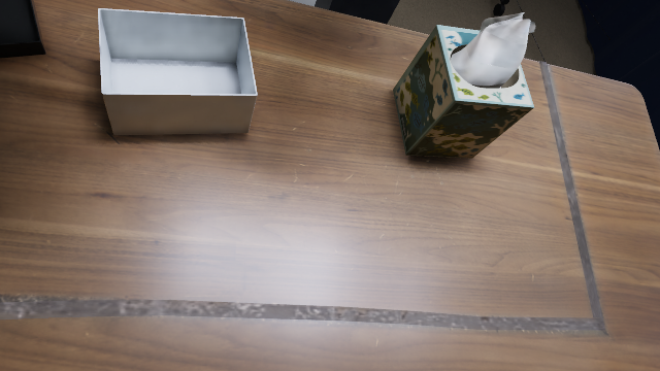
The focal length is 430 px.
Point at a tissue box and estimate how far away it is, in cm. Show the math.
Position in the image: (462, 131)
Endpoints: (408, 66), (498, 137)
Size in pixels = √((498 - 408)² + (137 - 66)²) = 115 px
Actual size ≈ 15.4 cm
Distance from the camera = focal length × actual size / size in pixels = 430 × 15.4 / 115 = 57.6 cm
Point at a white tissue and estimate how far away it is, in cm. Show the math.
Position in the image: (480, 60)
Endpoints: (479, 32), (517, 68)
Size in pixels = √((517 - 479)² + (68 - 32)²) = 52 px
Actual size ≈ 6.4 cm
Distance from the camera = focal length × actual size / size in pixels = 430 × 6.4 / 52 = 52.9 cm
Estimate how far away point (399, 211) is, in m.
0.57
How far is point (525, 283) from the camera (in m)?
0.59
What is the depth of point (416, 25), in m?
2.01
